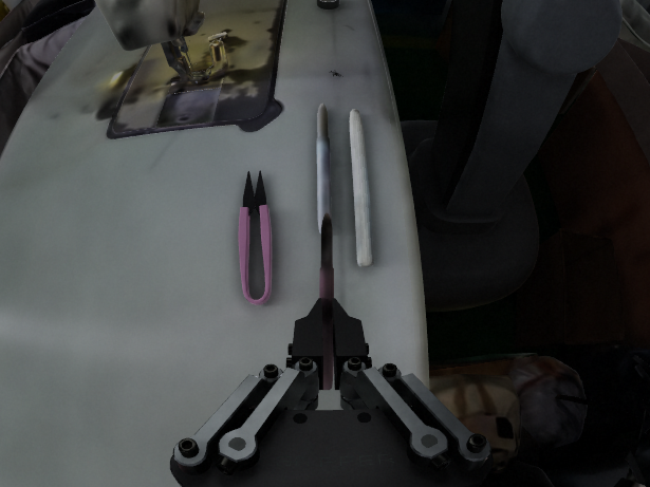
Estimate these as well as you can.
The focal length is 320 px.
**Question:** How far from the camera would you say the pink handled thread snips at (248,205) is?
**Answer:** Around 0.241 m

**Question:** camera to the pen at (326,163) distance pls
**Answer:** Around 0.249 m

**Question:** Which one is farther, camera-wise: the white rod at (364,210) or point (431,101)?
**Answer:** Point (431,101)

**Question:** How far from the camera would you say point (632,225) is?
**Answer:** Around 0.660 m

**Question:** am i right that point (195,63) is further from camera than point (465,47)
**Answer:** No

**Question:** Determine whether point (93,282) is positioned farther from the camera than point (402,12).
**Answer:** No

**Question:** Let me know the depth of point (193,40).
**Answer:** Around 0.328 m

